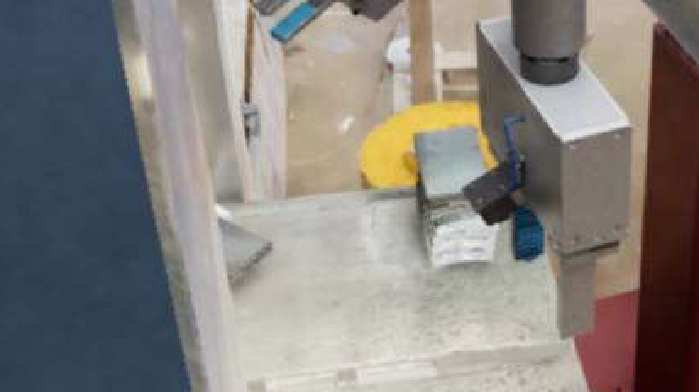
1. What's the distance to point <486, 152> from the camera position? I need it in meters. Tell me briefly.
From the viewpoint of this photo, point <486, 152> is 2.11 m away.
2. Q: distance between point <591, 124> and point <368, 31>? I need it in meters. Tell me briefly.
As the crow flies, point <591, 124> to point <368, 31> is 2.37 m.
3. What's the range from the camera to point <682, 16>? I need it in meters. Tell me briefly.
The range from the camera to point <682, 16> is 0.79 m.
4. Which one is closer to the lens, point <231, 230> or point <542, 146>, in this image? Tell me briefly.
Point <231, 230> and point <542, 146> differ in depth, and the closer of them is point <542, 146>.
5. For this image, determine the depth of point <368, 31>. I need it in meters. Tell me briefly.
From the lens, point <368, 31> is about 3.14 m away.
